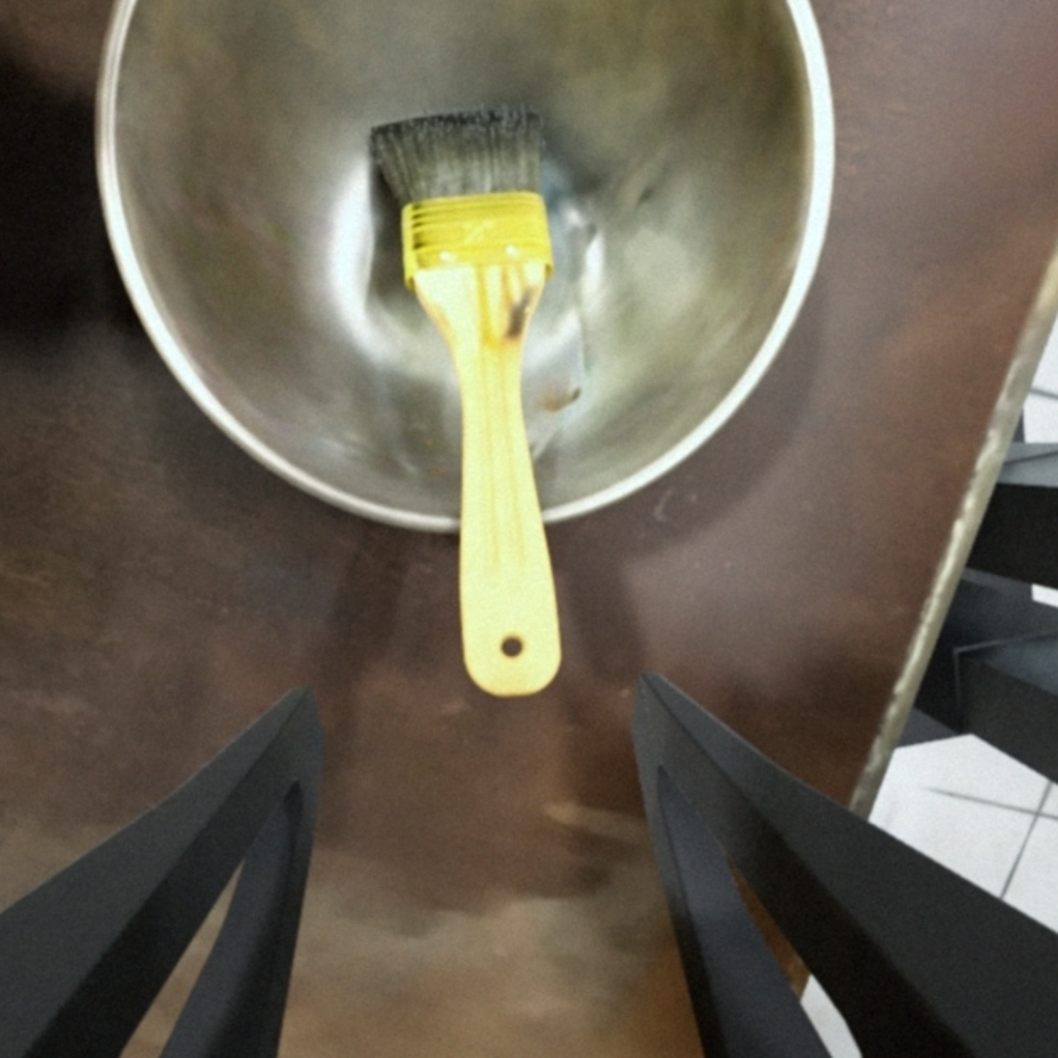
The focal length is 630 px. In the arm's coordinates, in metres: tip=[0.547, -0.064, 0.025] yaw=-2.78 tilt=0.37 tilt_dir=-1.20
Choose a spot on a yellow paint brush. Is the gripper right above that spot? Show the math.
Yellow paint brush: at (499, 258)
Spot straight below the gripper: (475, 638)
Gap right in the picture ≈ 0.011 m
Gap up in the picture ≈ 0.096 m
Picture right, in the arm's axes = (cos(yaw), sin(yaw)) = (cos(-2.78), sin(-2.78)) = (-0.935, -0.354)
Picture up, in the arm's axes = (-sin(yaw), cos(yaw)) = (0.354, -0.935)
Move = gap right · picture right + gap up · picture up = 0.011 · (-0.935, -0.354) + 0.096 · (0.354, -0.935) = (0.024, -0.094) m
Target = tip + move = (0.547, -0.064) + (0.024, -0.094) = (0.571, -0.158) m
Distance to move = √(0.024² + (-0.094)²) = 0.097 m
Lined up (within 0.02 m)? 0.097 ≥ 0.02, so no
